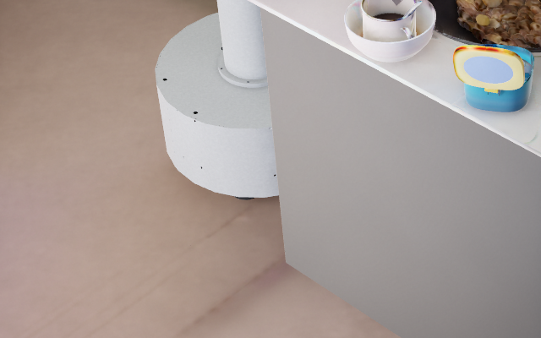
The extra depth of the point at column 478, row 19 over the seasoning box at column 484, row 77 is 0.50 metres.
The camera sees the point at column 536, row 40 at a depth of 3.48 metres.
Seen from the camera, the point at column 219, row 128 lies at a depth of 3.97 metres.
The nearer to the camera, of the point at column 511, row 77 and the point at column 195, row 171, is the point at column 511, row 77.
